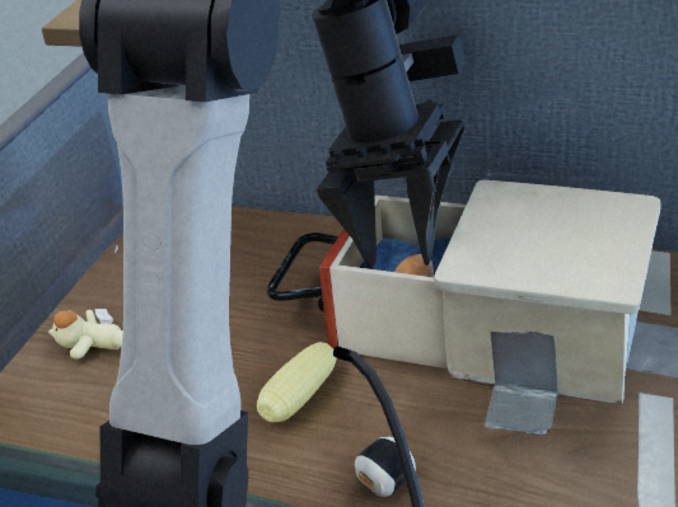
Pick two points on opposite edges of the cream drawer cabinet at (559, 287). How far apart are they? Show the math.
True size: about 15.0 cm
Opposite edges: (437, 267), (641, 301)
Apparent size = sqrt((641 - 437)^2 + (301 - 267)^2) = 207 px
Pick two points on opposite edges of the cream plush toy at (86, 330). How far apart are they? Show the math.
True size: about 5.4 cm
Opposite edges: (54, 338), (114, 324)
Apparent size = sqrt((114 - 54)^2 + (338 - 324)^2) = 62 px
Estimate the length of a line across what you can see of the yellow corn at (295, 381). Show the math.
True size: about 3.2 cm
Opposite edges: (281, 367), (310, 396)
Apparent size = sqrt((310 - 281)^2 + (396 - 367)^2) = 41 px
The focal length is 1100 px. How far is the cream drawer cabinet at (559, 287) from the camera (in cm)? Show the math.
Distance from the camera = focal length * true size / apparent size = 1100 * 15.0 / 207 = 79.7 cm
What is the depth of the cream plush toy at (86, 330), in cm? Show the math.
Distance from the camera = focal length * true size / apparent size = 1100 * 5.4 / 62 = 95.8 cm
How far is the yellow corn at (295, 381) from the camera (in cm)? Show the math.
Distance from the camera = focal length * true size / apparent size = 1100 * 3.2 / 41 = 85.9 cm
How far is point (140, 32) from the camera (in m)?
0.573
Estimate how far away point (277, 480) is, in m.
0.818
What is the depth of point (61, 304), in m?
1.042
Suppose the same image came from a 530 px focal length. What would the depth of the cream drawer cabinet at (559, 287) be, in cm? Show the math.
Distance from the camera = focal length * true size / apparent size = 530 * 15.0 / 207 = 38.4 cm
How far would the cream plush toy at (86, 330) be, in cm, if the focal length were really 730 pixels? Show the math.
Distance from the camera = focal length * true size / apparent size = 730 * 5.4 / 62 = 63.6 cm
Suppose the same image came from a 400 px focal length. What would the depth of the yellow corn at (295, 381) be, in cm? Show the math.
Distance from the camera = focal length * true size / apparent size = 400 * 3.2 / 41 = 31.2 cm
